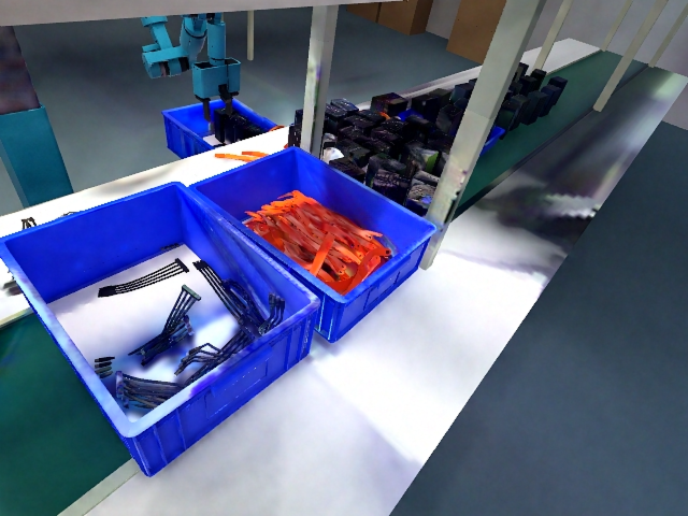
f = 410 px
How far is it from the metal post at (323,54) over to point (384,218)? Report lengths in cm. 45.7
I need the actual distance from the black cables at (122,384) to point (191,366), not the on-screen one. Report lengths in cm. 12.3
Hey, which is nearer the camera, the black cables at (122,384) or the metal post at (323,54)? black cables
